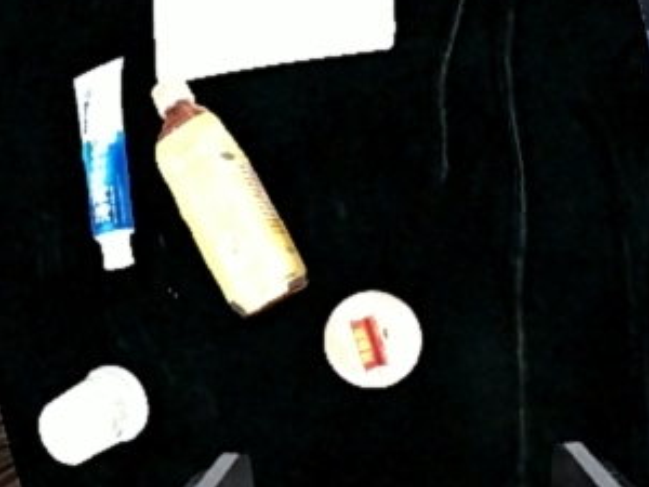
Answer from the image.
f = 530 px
- Report the depth value at the yellow bottle seen at 204,174.
- The depth is 15.7 inches.
- Does the gap between the lens and pixel 310,438 exceed 7.2 inches?
- yep
- Estimate the camera's range to pixel 459,68.
- About 16.9 inches from the camera.
- What depth does the camera see pixel 531,241 at?
- Looks like 16.5 inches.
- Taking depth into account, what's the distance between the yellow bottle seen at 204,174 and pixel 602,425?
- I'd say 15.7 inches.
- What is the distance between the camera and pixel 184,314?
- The camera is 18.2 inches from pixel 184,314.
- Q: distance between pixel 459,68 and pixel 184,314?
- Somewhere around 12.5 inches.
- Looking at this photo, what's the depth of pixel 290,22?
- Somewhere near 16.9 inches.
